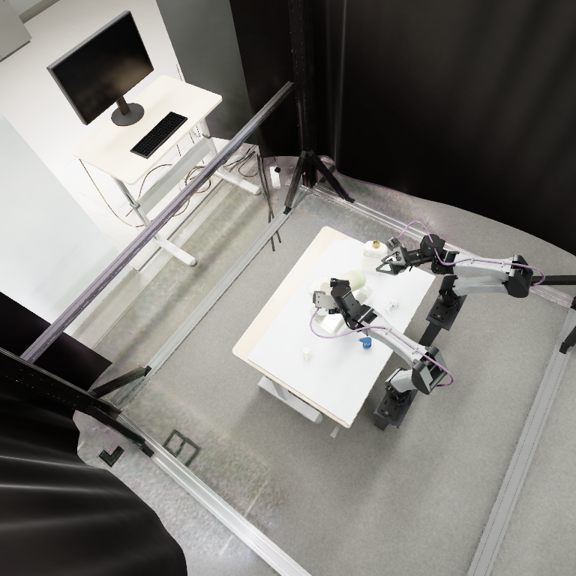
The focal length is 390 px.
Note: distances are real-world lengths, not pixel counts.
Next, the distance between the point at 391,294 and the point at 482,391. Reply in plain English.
distance from the point at 391,294 to the point at 482,391 is roughly 84 cm
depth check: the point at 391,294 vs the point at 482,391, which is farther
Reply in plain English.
Out of the point at 391,294 and the point at 482,391, the one further from the camera is the point at 482,391.
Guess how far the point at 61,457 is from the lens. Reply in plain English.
The camera sees the point at 61,457 at a depth of 180 cm.
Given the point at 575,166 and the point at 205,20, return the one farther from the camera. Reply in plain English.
Out of the point at 575,166 and the point at 205,20, the one further from the camera is the point at 205,20.
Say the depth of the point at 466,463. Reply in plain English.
The point at 466,463 is at a depth of 191 cm.
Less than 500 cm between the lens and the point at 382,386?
Yes
